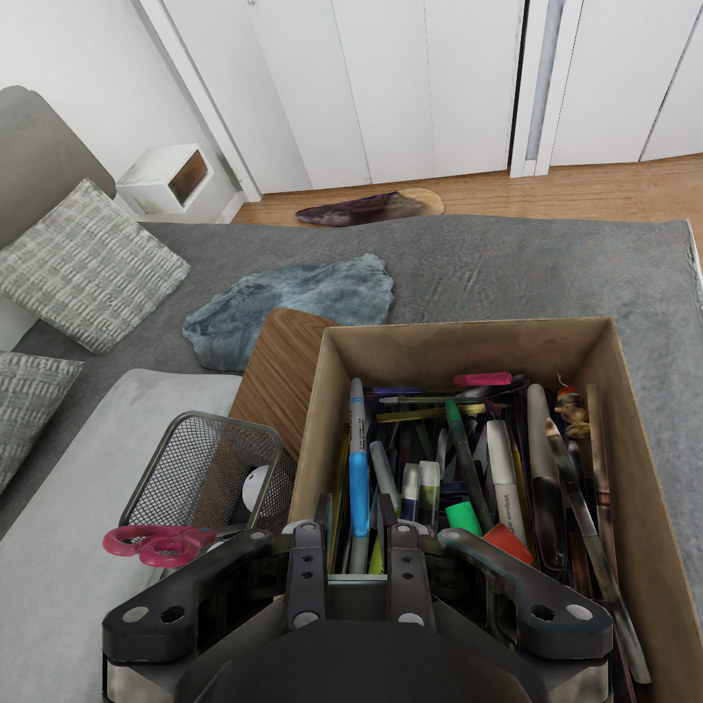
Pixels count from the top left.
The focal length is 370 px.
Prompt: The pink handled scissors at <187, 536> or the cushion at <124, 268>: which one is farther away from the camera? Format: JSON
Response: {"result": "cushion"}

Prompt: What is the distance between the pen at <451, 411> and the pink handled scissors at <187, 536>, measured point to point? Measure in mm. Format: JSON
Response: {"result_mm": 211}

Prompt: nearer the camera? the wire basket at <239, 511> or the pen at <451, 411>
Format: JSON
Response: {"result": "pen"}

Prompt: For the spot at <174, 335> and the spot at <344, 583>, whose distance to the camera is larger? Format: JSON
Response: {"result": "spot at <174, 335>"}

Prompt: Of the two, the spot at <95, 634> and the spot at <108, 287>, which is closest to the camera? Format: JSON
Response: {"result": "spot at <95, 634>"}

Prompt: Distance of the spot at <287, 290> from the lens? Measure in mm. Format: JSON
Response: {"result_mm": 1140}

Prompt: Estimate how far from the lens the spot at <541, 254> is. Measure in mm. Format: JSON
Response: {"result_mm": 1041}

